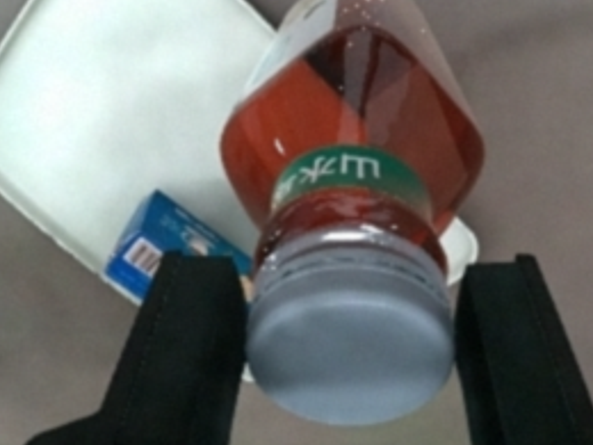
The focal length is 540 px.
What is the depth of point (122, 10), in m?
0.33
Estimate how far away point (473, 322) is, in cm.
9.2
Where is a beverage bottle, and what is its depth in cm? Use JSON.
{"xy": [354, 140], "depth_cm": 13.0}
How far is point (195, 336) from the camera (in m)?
0.09
